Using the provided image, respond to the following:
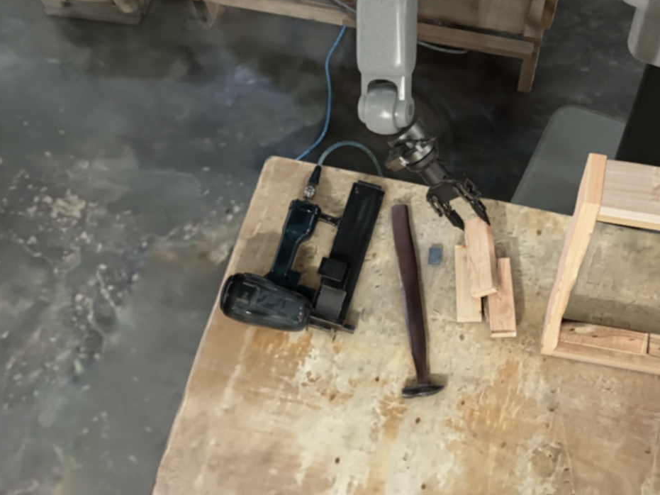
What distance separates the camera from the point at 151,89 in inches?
117.88

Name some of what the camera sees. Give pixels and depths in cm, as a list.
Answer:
- light wood block (567,325): 162.2 cm
- black pneumatic nail gun (281,297): 169.1 cm
- hammer (418,325): 169.2 cm

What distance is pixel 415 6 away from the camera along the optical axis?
60.33 inches

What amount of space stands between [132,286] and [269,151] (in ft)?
2.03

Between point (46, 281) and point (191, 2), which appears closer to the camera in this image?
point (46, 281)

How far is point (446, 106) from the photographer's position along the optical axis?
110.31 inches

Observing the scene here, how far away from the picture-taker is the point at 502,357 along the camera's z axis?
1.66 m

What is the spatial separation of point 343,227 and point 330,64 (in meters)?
1.28

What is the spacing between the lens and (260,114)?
2.89 metres

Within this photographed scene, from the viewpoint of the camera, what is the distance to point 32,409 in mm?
2574

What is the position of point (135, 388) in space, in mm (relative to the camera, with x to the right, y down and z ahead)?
(-580, 420, 2556)

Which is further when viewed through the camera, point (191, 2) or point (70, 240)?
point (191, 2)

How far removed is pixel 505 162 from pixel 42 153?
1.56 m

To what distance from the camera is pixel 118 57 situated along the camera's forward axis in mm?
3070

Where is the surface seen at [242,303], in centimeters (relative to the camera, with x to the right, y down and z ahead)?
(-17.2, 11.0, 168.1)

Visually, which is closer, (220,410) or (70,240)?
(220,410)

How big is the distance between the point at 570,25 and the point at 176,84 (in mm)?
1346

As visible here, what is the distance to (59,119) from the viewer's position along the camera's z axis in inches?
117.94
